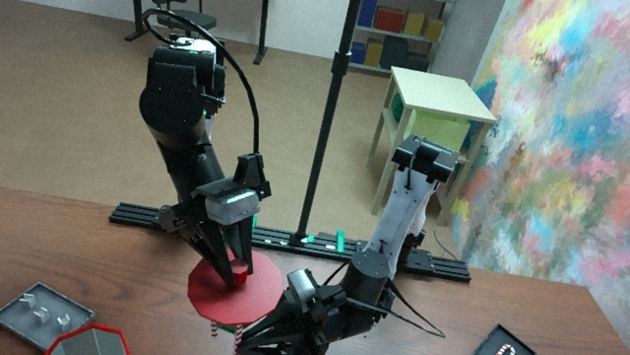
### Tell me which of the black tray @ (497, 343) and the spot at pixel (283, 349) sits nearer to the lens.
the spot at pixel (283, 349)

### Checking: how far is the spot at pixel (445, 95) from my camera right now? Round it. Say it as you would aloud.
two hundred thirteen centimetres

### Which is further into the scene, the spot at pixel (139, 261) or the spot at pixel (226, 276)?
the spot at pixel (139, 261)

### If you stretched a string from the spot at pixel (516, 101) straight to the black tray @ (497, 343), how long would it be? Round it. Say it as you would aloud.
one hundred thirty-nine centimetres

### Which one is less deep in the scene, the spot at pixel (516, 101) or the spot at pixel (273, 221)?
the spot at pixel (516, 101)

### Give the 3D distance separating the spot at pixel (226, 276) and the spot at pixel (512, 258). Round it. Say it as you would aloud.
one hundred sixty centimetres

### What distance separates the spot at pixel (512, 258) from the camera? Round it. Say it as you would aloud.
one hundred sixty-seven centimetres

